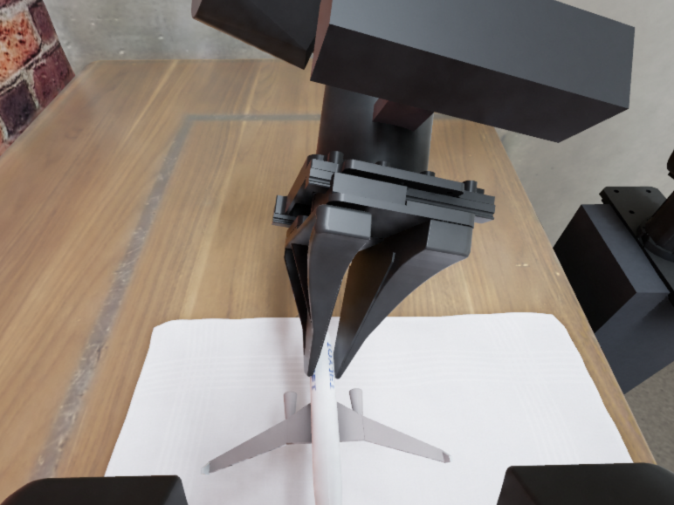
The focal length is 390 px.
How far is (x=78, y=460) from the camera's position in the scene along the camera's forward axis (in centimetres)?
28.0

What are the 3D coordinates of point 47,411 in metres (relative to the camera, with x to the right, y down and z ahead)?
(-0.245, 0.134, 0.306)

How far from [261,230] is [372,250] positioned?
0.896 ft

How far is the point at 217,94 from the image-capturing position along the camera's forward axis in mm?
696

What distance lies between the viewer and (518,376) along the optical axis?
0.340 meters

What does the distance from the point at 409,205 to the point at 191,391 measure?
266 millimetres

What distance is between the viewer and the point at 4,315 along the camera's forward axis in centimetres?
37.0

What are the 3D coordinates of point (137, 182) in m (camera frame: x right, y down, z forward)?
(-0.271, -0.093, 0.521)

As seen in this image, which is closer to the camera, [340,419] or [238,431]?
[340,419]

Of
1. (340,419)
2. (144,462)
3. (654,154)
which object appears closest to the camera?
(340,419)

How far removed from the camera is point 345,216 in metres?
0.145

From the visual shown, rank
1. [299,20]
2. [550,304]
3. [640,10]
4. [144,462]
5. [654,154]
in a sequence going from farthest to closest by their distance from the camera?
[654,154] > [640,10] > [550,304] > [144,462] > [299,20]

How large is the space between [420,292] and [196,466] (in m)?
0.260

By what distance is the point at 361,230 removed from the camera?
0.480 feet

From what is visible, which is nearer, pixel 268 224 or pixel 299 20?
pixel 299 20

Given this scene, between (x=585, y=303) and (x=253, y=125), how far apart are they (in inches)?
20.86

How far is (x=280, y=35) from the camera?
0.570 ft

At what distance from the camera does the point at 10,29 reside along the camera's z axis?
576mm

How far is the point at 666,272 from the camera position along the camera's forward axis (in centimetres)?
42.9

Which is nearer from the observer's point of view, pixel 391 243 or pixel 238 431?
pixel 391 243

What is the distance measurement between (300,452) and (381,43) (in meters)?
0.282

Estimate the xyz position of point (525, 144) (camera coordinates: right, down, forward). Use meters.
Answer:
(0.431, -0.246, 0.948)

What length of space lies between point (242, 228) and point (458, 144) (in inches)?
13.63
